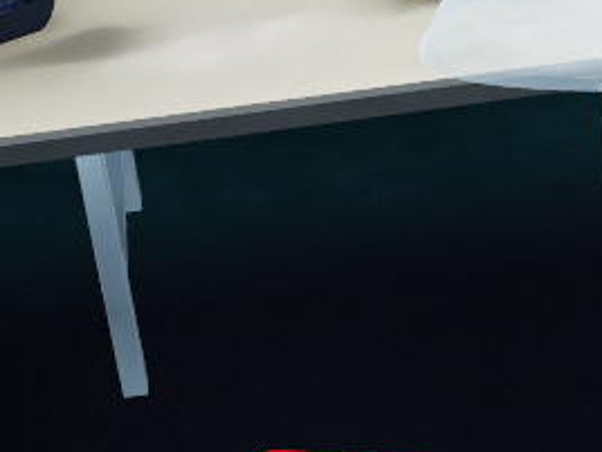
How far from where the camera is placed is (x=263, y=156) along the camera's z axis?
5033 millimetres

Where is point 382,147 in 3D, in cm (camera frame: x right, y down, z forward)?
(12.9, -12.4, 501.4)

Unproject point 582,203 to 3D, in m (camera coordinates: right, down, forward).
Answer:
(0.429, -0.034, 4.843)

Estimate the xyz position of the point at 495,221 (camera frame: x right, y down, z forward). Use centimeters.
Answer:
(29.5, -0.7, 483.5)

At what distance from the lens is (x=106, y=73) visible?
3.953 meters

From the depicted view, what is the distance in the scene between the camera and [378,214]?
16.017ft

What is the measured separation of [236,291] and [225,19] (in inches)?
33.24

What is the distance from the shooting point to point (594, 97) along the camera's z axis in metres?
5.050

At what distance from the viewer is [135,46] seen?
399.1 centimetres

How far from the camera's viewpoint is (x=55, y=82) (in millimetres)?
3951

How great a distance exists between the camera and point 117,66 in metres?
3.961

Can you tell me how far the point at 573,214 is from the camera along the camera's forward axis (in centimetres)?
482.5

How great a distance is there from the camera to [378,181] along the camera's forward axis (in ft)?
16.234
